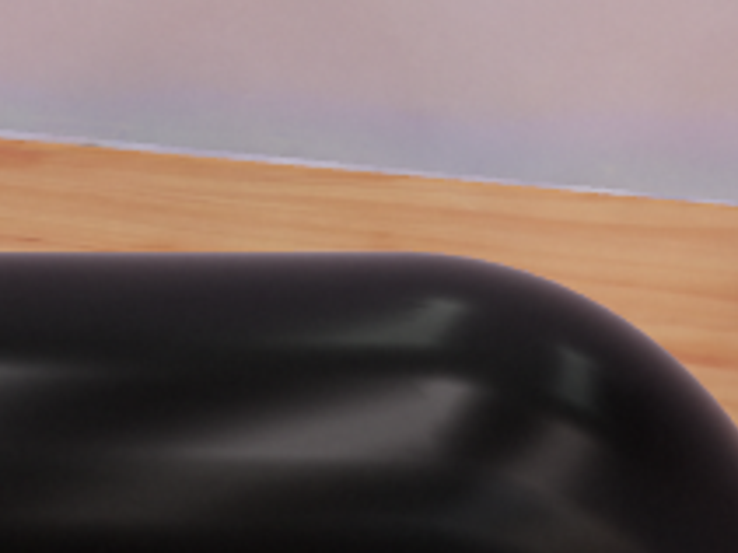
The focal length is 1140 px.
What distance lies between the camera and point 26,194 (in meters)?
0.523

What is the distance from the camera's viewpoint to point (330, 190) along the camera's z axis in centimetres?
52.0

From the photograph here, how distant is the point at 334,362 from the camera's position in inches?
1.90

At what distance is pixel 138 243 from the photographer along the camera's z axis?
482 mm

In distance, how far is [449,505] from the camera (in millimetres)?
46

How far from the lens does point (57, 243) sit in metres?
0.484

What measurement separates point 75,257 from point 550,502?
0.025 meters

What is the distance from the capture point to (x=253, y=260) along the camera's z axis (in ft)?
0.178

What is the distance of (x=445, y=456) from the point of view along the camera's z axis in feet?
0.154

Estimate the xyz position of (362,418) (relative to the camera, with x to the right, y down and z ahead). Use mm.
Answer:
(0, 6, 47)

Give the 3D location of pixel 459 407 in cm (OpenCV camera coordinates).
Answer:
(0.4, 0.5, 4.8)

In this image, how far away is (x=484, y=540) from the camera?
4.6 centimetres

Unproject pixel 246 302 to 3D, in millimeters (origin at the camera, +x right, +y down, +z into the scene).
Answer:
(-5, 1, 50)
